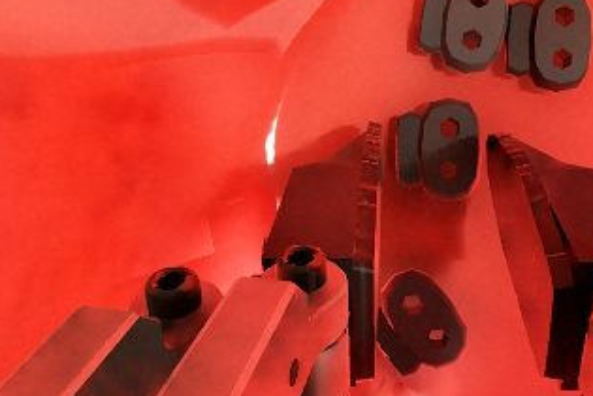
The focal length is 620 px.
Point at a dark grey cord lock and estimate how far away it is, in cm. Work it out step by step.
Location: (416, 131)
Edges: (438, 99), (438, 197)
Size in the image = 197 - 99 = 98 px
Actual size ≈ 2.1 cm
Distance = focal length × actual size / size in the image = 620 × 2.1 / 98 = 13.3 cm
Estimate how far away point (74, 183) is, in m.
0.109
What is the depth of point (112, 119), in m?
0.115
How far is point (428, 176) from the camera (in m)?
0.131
